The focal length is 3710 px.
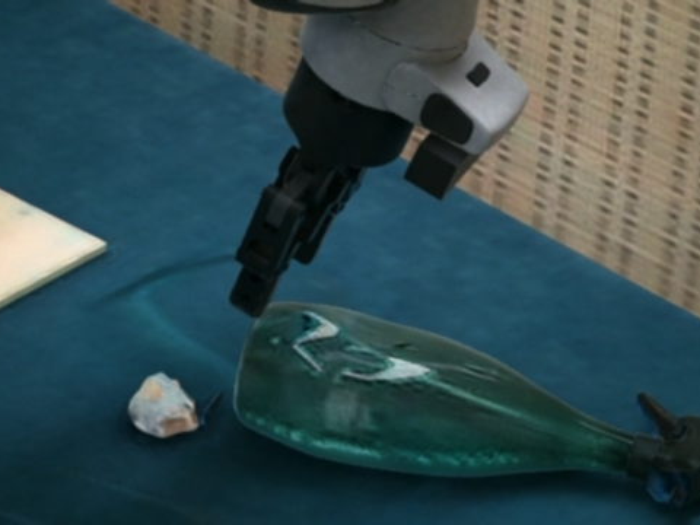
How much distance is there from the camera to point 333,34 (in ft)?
6.753

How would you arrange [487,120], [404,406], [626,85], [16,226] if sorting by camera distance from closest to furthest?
[487,120], [404,406], [16,226], [626,85]

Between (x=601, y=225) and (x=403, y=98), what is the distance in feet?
2.599

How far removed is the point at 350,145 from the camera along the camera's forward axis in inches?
82.43

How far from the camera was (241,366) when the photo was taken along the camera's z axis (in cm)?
222.2

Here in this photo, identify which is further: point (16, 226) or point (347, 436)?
point (16, 226)

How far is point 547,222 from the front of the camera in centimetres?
287.5

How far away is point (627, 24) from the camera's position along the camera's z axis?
8.998 feet

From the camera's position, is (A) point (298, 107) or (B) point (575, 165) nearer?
(A) point (298, 107)

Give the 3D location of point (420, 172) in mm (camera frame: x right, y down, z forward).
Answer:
(39, -50, 2070)

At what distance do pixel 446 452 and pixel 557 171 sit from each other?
673 mm

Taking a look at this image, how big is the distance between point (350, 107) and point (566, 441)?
267mm

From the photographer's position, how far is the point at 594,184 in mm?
2825

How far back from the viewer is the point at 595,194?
9.276ft

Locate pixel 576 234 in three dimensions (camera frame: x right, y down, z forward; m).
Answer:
(0.175, -0.022, 2.857)

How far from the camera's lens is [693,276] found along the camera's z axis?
278.5cm

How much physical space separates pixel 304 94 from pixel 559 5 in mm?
720

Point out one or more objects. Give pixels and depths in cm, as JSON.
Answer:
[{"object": "green bottle", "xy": [376, 403], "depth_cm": 220.0}]
